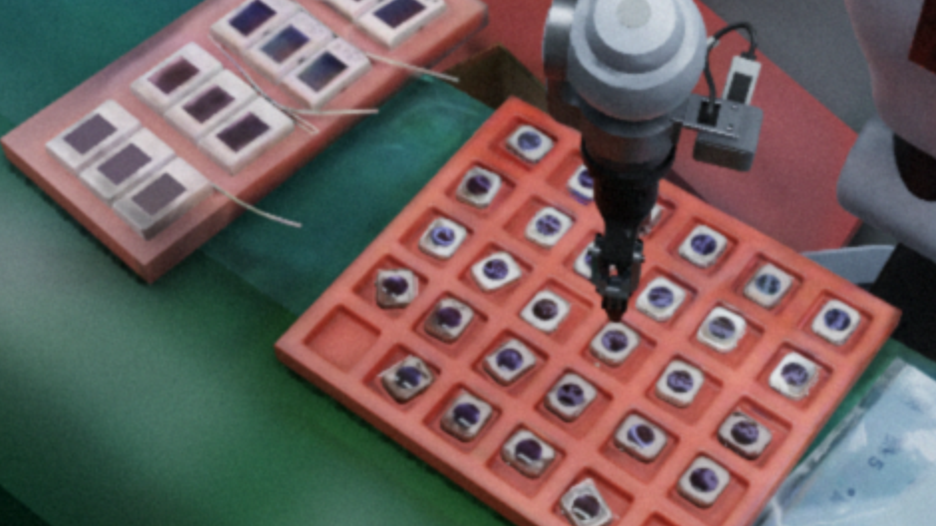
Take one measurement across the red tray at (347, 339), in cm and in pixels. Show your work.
Real size ≈ 47.0 cm
Opposite edges: (404, 207), (789, 474)
Size in pixels = √((789 − 404)² + (474 − 207)²) = 469 px
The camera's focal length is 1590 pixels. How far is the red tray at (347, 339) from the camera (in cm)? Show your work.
Distance from the camera = focal length × real size / size in pixels = 1590 × 47.0 / 469 = 159.3 cm
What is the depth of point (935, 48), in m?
1.327
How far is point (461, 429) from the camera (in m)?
1.470
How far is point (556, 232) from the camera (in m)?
1.600
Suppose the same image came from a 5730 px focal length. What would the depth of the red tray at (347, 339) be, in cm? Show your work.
Distance from the camera = focal length × real size / size in pixels = 5730 × 47.0 / 469 = 574.2 cm
